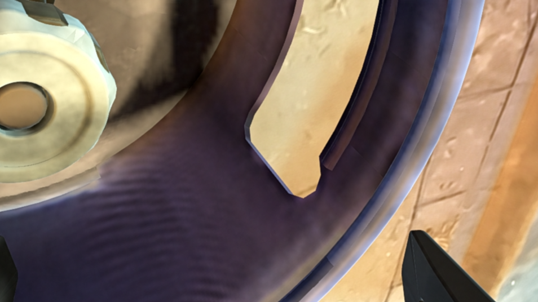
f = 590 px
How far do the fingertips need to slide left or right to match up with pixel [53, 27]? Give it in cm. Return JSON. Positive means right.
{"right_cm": -2.7}
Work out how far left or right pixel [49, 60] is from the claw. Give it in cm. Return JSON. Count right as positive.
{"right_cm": -2.9}
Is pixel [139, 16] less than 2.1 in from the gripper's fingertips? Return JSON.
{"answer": false}
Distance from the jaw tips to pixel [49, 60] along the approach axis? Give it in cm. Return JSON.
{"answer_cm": 1.1}
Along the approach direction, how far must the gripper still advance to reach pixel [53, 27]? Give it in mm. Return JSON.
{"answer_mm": 14}
